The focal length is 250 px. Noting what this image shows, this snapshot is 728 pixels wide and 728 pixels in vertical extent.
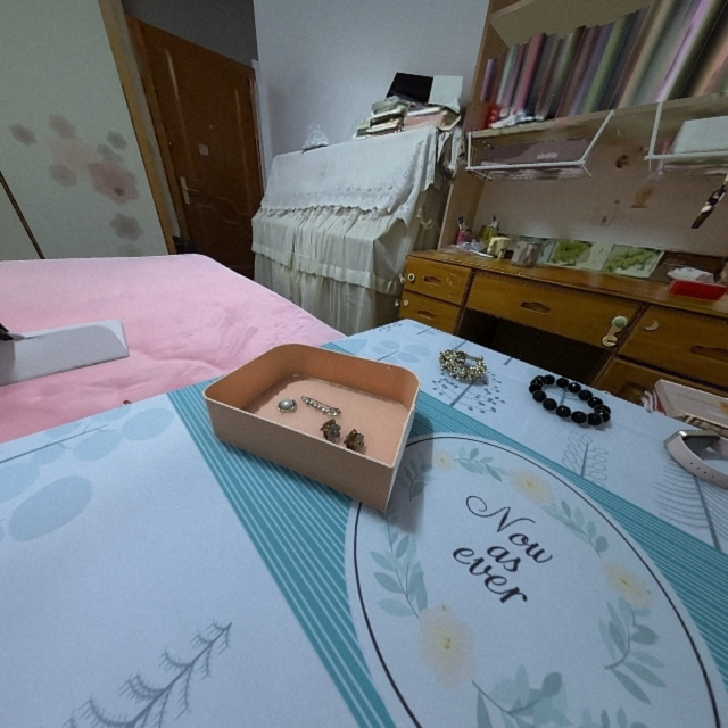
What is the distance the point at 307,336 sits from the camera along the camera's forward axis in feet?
2.404

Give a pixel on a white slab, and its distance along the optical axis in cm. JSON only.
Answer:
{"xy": [106, 340], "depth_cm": 54.8}

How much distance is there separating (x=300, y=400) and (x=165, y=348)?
0.539m

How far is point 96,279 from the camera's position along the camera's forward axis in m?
1.064

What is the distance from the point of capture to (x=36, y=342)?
19.14 inches

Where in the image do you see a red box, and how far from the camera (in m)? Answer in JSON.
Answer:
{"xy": [704, 287], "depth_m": 0.707}

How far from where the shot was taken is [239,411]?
199 millimetres

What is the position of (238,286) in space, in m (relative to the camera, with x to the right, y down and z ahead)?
(-0.544, -0.338, 1.082)

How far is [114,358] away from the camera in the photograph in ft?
1.811

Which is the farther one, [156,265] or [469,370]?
[156,265]

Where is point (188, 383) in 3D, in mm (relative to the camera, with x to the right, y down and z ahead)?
(-358, 41, 508)

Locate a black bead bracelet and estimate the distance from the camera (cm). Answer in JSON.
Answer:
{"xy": [596, 404], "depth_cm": 31.2}

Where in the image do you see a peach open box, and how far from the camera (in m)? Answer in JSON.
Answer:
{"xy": [380, 410], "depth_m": 0.282}

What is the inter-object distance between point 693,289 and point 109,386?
1.484 meters

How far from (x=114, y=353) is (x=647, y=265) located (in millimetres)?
1803

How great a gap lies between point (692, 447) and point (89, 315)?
1285 mm

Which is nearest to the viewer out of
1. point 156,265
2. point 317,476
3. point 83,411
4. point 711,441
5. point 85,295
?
point 317,476

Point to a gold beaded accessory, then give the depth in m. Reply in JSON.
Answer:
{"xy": [446, 356], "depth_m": 0.369}

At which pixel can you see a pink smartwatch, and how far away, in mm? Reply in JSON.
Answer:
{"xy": [684, 444], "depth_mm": 246}

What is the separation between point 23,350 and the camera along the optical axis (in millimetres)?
473

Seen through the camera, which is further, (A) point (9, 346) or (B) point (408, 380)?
(A) point (9, 346)

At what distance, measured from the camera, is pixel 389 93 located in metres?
1.310

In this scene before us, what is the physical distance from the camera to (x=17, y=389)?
0.447 m
